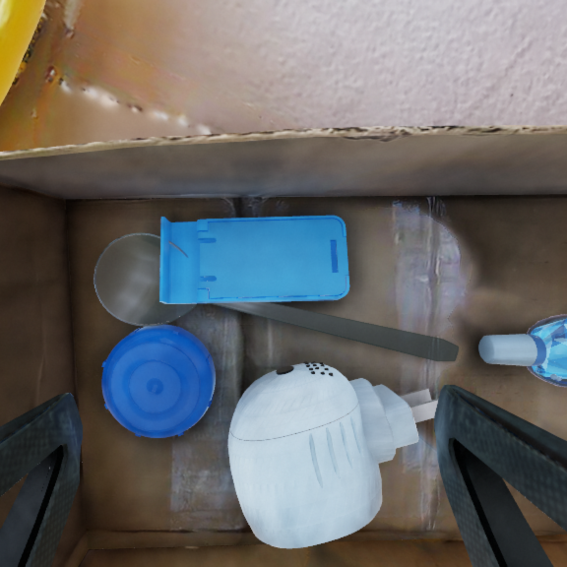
The round blue container near (138, 387) closer than 50 millimetres to the fingertips? Write 1 for yes and 0 for no. 0
Tell me whether the jaws would still fall short of the blue phone stand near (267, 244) once pushed 200 millimetres along their axis. Write 1 for yes and 0 for no. 0
Would the tool's pointing direction hit within 30 millimetres of the blue phone stand? Write 1 for yes and 0 for no. 1
In its own camera frame, must the tool tip rise or drop to point straight at the spot at pixel (506, 147)? Up from the camera's view.
What translation of the gripper, in its own frame, lands the fingertips on the spot at pixel (258, 543)? Move 4 millimetres right, 122 millimetres down and 38 millimetres forward.
What direction, left or right, puts the gripper in line with the spot at pixel (360, 375)? Right.
Give the lateral move that would center the gripper on the spot at pixel (506, 147). I'd say 75 millimetres right.
